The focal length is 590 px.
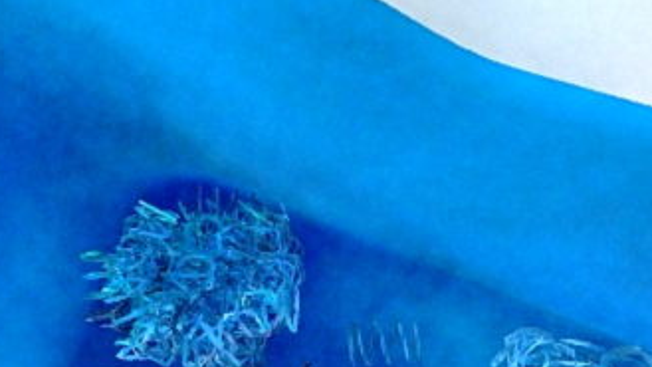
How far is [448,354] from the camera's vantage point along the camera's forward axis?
0.332 ft

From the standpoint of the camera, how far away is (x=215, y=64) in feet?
0.20

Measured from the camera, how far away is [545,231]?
68 millimetres

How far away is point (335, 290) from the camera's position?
0.10 metres

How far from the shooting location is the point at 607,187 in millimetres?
54

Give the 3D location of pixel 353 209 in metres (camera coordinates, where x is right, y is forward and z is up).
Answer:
(0.003, 0.089, -0.004)

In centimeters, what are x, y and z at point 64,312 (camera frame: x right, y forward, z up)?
(-4.7, 10.0, -2.3)

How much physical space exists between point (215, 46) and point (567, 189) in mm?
35

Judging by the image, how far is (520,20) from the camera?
10.9cm

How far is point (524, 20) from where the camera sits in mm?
109

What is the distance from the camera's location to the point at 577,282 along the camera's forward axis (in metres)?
0.08

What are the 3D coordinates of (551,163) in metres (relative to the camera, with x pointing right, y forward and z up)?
(0.018, 0.054, 0.002)

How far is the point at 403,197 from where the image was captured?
76 mm
